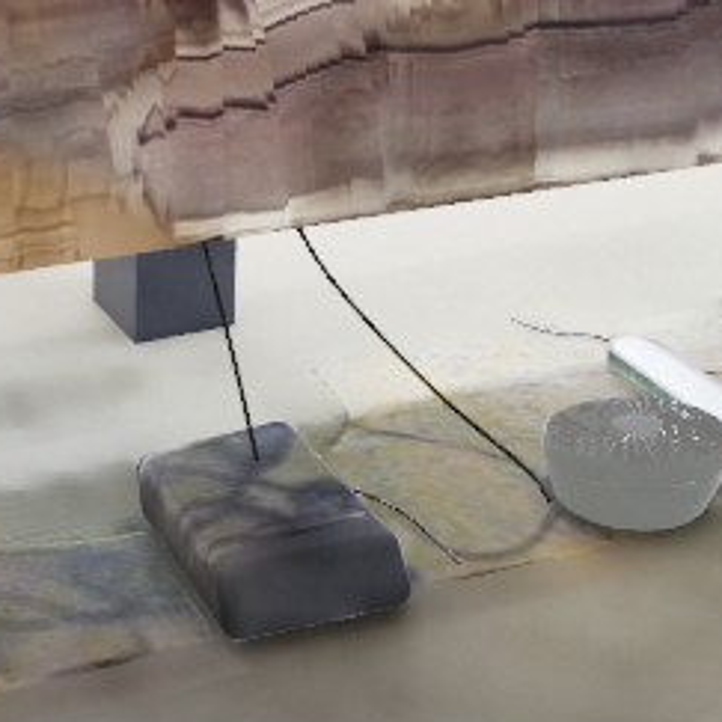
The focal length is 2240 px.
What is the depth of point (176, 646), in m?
2.27
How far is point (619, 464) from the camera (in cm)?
241.1
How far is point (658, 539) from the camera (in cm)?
244.6
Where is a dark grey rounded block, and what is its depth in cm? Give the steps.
Position in the image: (283, 518)
Edges: (170, 554), (368, 505)
Apparent size = sqrt((368 - 170)^2 + (554 - 505)^2) = 204 px
Actual size: about 21.5 cm
Distance from the camera = focal length * actual size / apparent size = 2240 * 21.5 / 204 = 236.1 cm
